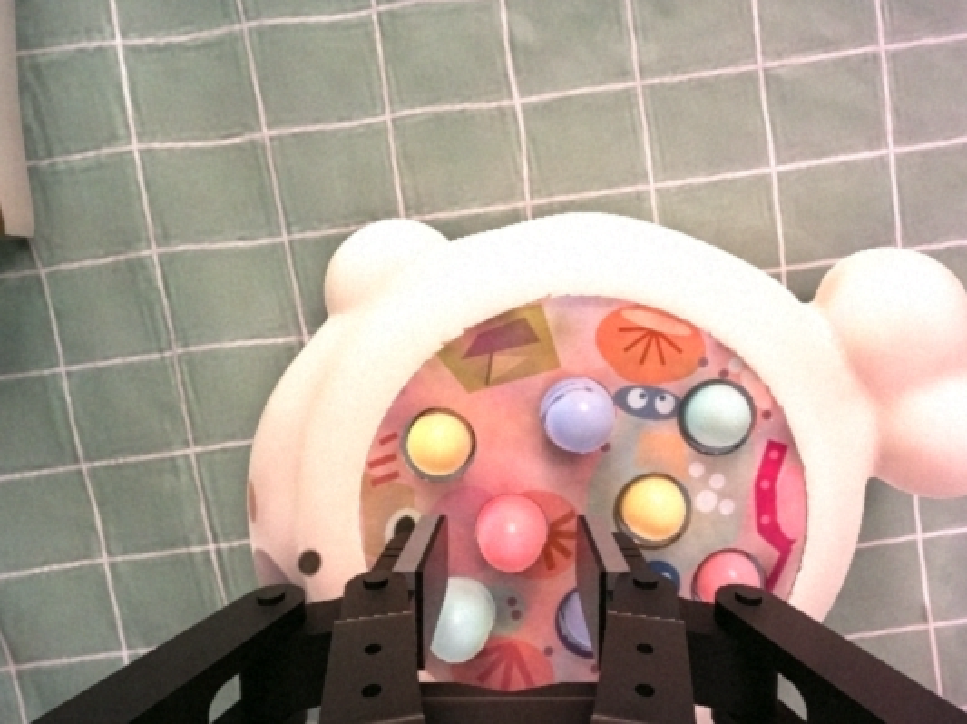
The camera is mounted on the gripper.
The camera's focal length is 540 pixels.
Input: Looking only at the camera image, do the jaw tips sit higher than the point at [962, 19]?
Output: No.
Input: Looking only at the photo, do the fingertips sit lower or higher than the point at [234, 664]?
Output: Higher.
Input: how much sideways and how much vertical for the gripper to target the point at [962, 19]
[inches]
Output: 6.7 inches to the right, 7.0 inches up.
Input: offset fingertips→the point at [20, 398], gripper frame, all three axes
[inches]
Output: 7.6 inches to the left, 1.3 inches up, 2.7 inches forward.
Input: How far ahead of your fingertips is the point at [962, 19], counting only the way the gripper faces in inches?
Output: 2.9 inches.
